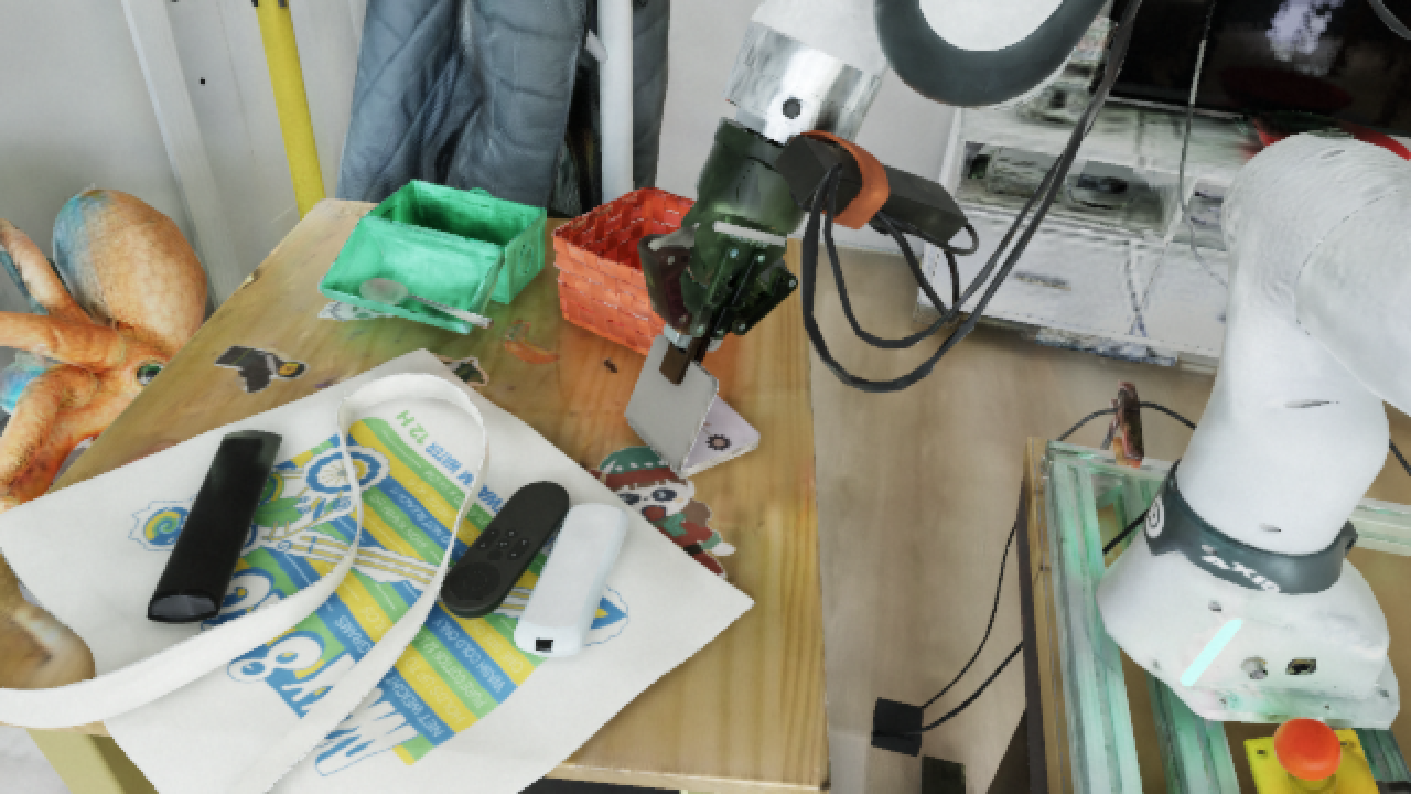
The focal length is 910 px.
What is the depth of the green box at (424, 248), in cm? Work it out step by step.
Real size ≈ 15.9 cm
Endpoints: (352, 230), (535, 277)
Size in pixels = √((535 − 352)² + (277 − 230)²) = 189 px
Depth = focal length × real size / size in pixels = 910 × 15.9 / 189 = 76.6 cm
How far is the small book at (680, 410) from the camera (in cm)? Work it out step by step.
Real size ≈ 8.9 cm
Endpoints: (642, 368), (726, 460)
Size in pixels = √((726 − 642)² + (460 − 368)²) = 125 px
Depth = focal length × real size / size in pixels = 910 × 8.9 / 125 = 64.8 cm
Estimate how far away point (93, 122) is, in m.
1.747
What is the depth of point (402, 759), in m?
0.450
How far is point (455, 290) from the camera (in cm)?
78.7
